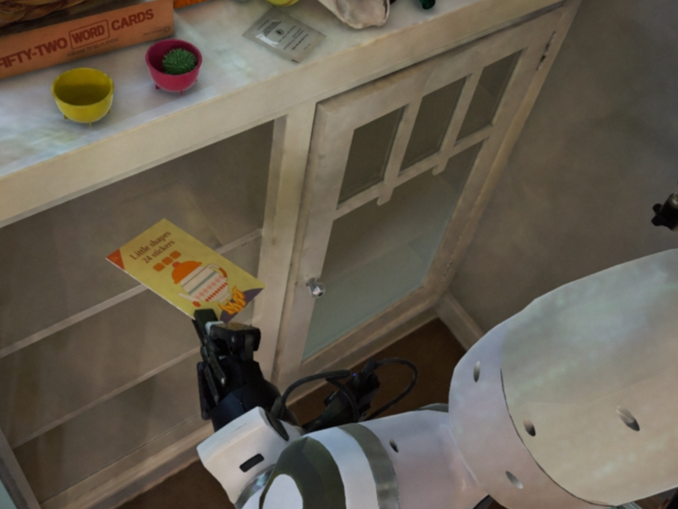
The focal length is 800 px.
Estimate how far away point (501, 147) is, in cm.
152.2
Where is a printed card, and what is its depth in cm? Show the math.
Pixel: (165, 248)
Opposite edges: (133, 238), (241, 309)
Size in the image = √((241 - 133)² + (309 - 238)²) = 129 px
Physical size ≈ 14.6 cm
Distance = focal length · physical size / size in the image = 800 · 14.6 / 129 = 90.5 cm
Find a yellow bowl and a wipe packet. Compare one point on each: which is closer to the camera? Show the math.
Yellow bowl: at (75, 87), depth ≈ 83.0 cm
Wipe packet: at (294, 42), depth ≈ 93.7 cm
Compare the depths: 83.0 < 93.7
Closer: yellow bowl
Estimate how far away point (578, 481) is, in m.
0.371
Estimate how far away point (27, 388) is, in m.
1.338
